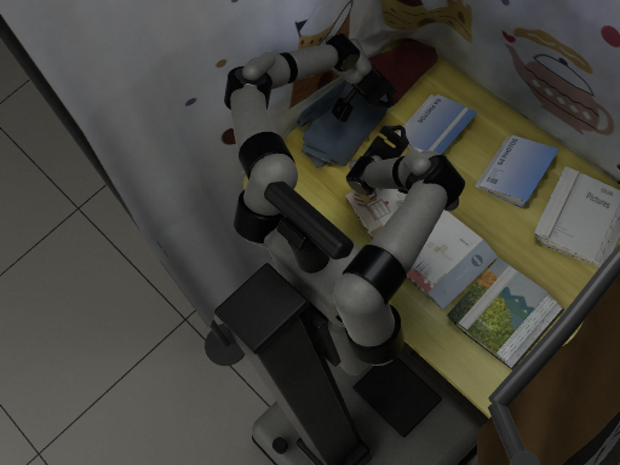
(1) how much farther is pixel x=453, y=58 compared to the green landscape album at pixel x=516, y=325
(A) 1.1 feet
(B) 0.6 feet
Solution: A
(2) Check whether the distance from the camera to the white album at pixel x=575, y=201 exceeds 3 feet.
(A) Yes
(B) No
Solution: A
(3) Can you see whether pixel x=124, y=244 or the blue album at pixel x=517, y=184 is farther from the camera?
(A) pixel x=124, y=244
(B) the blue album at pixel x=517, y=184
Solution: A
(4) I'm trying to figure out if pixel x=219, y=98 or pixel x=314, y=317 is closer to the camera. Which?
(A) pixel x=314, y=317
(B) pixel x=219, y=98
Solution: A
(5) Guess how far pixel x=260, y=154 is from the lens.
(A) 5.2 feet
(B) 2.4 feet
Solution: A
